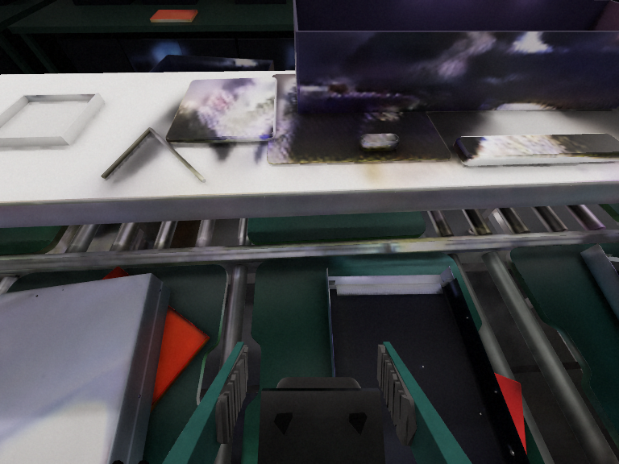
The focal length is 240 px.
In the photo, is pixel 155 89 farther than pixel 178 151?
Yes

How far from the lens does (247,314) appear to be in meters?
1.272

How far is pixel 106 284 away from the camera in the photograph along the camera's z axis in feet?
1.481

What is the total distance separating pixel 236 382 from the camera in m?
0.123

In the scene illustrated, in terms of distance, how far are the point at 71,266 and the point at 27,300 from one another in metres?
0.164

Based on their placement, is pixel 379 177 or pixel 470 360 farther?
pixel 470 360

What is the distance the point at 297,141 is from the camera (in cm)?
29.0

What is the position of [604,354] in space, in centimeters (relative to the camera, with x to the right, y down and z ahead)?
(59.7, 24.7, 48.5)

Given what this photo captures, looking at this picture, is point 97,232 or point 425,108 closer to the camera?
point 425,108

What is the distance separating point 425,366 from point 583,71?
0.494 meters

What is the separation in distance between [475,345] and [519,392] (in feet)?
0.348

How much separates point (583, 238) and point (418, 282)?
0.494 m

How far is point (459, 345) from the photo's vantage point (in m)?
0.473

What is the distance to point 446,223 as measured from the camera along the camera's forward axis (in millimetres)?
689

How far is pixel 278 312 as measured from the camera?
52.6cm

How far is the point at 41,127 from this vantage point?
299 millimetres

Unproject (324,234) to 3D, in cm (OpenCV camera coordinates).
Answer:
(4.0, 0.8, 64.3)
